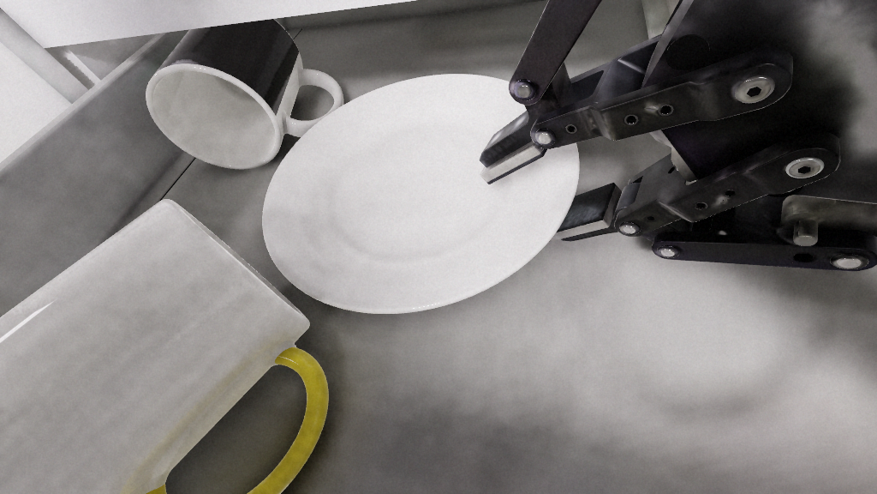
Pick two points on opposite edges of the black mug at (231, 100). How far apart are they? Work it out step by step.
Physical size ≈ 12.0 cm
Edges: (182, 149), (293, 40)
Apparent size = √((293 - 182)² + (149 - 40)²) = 156 px
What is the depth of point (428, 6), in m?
0.359
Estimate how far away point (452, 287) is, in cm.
15.9
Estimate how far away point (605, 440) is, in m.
0.132
